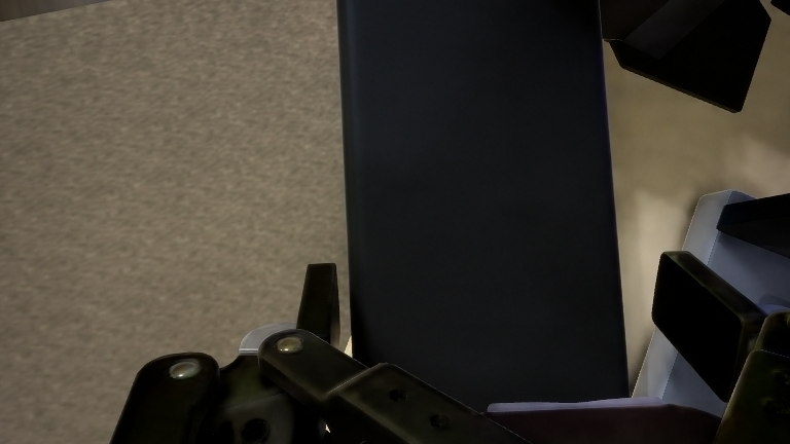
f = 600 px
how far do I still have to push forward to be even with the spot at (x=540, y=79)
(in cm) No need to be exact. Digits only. 1
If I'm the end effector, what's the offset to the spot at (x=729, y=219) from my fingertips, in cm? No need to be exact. right: 7 / up: 1 / forward: 1
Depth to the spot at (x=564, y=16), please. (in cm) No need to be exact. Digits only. 17
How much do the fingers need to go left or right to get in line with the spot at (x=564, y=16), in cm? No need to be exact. right: 2
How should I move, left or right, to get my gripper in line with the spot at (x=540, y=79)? right
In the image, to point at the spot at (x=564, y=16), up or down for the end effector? up
